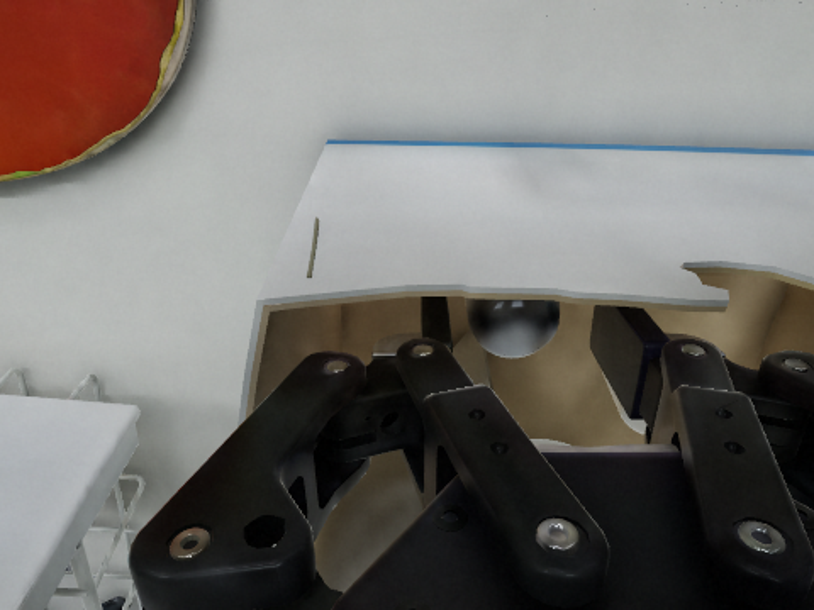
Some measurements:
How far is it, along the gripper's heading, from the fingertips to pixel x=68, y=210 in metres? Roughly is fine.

0.07 meters

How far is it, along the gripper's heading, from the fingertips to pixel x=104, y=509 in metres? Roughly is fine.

0.09 meters

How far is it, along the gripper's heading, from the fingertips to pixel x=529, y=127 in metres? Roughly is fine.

0.07 meters

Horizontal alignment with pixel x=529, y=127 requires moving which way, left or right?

right

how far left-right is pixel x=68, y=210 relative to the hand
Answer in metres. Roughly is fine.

0.17 meters left

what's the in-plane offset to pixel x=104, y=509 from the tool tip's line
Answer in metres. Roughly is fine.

0.21 meters left; 0.17 meters down

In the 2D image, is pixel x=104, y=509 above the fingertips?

no

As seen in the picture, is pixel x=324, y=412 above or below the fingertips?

below

